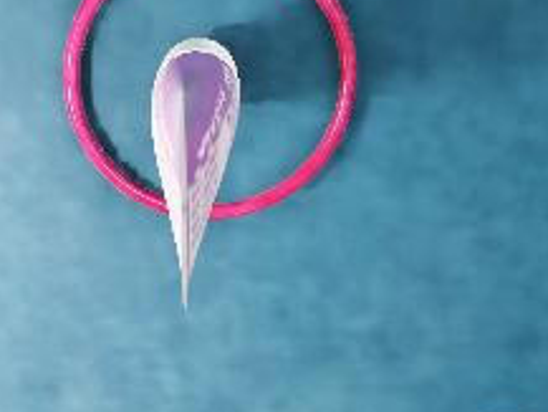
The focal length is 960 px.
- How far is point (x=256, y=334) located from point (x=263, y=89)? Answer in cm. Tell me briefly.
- The vector from point (x=256, y=334) to point (x=263, y=89) has a length of 11.4 centimeters.
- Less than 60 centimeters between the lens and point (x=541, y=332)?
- yes
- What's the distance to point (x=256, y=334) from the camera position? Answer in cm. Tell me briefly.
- Point (x=256, y=334) is at a depth of 43.6 centimeters.
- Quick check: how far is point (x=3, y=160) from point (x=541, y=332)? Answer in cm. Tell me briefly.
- The segment joining point (x=3, y=160) and point (x=541, y=332) has a length of 25.2 centimeters.
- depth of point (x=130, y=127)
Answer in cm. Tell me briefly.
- Point (x=130, y=127) has a depth from the camera of 40.0 centimeters.
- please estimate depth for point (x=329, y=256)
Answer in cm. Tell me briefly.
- Point (x=329, y=256) sits 42.4 centimeters from the camera.
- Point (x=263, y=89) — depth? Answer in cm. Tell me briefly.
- The distance from the camera to point (x=263, y=89) is 39.7 centimeters.
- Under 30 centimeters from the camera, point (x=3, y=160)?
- no
